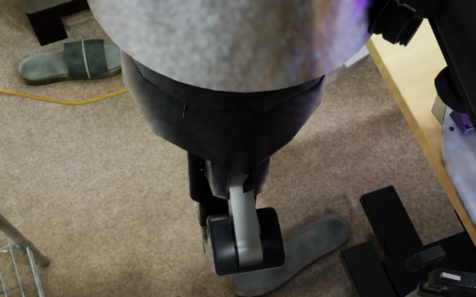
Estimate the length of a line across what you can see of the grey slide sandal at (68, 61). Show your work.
Physical size ≈ 9.6 cm
Edge pixels: (66, 42), (70, 80)
Size in pixels = √((70 − 66)² + (80 − 42)²) = 38 px
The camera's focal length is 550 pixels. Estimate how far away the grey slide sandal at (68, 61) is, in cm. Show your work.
Distance = focal length × physical size ÷ size in pixels = 550 × 9.6 ÷ 38 = 138.9 cm
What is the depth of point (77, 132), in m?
1.386
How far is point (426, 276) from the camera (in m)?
1.159
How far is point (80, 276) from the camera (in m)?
1.230
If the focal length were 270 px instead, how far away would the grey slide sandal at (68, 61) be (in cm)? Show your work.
Distance = focal length × physical size ÷ size in pixels = 270 × 9.6 ÷ 38 = 68.2 cm
